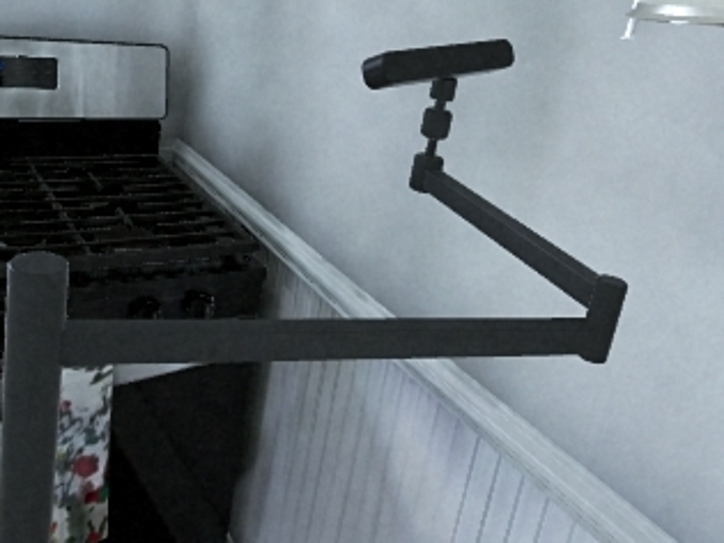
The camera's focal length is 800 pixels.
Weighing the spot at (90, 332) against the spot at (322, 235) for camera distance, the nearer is the spot at (90, 332).
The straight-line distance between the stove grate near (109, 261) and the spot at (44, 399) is 859 millimeters.
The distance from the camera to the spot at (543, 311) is 1026 millimeters.
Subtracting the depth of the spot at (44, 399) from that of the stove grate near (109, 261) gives 822 millimeters.
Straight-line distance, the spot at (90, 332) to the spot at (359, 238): 916 millimeters.
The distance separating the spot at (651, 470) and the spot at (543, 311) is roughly 213 millimeters.
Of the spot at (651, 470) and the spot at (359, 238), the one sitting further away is the spot at (359, 238).
